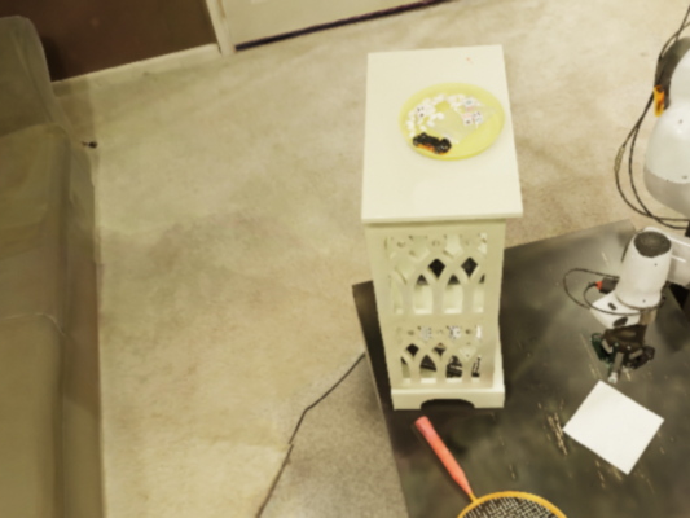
The clear plastic wrapper near x=470, y=112 is it farther from camera than pixel x=70, y=304?
(1) Yes
(2) No
(2)
Compute the norm of the vector from the badminton racket near x=422, y=422 to pixel x=328, y=176.
(1) 1.30m
(2) 2.10m
(3) 0.80m
(1)
How far from the camera would you say the white shelf stand near x=429, y=219 is?
(1) 2.74m
(2) 1.82m
(3) 4.12m
(4) 1.21m
(4)
How far is pixel x=337, y=218 from where the picture was taken?
(1) 2.69m
(2) 1.82m
(1)
Estimate depth: the white paper napkin near x=618, y=439.
(1) 1.70m
(2) 1.02m
(3) 0.61m
(4) 2.82m
(1)
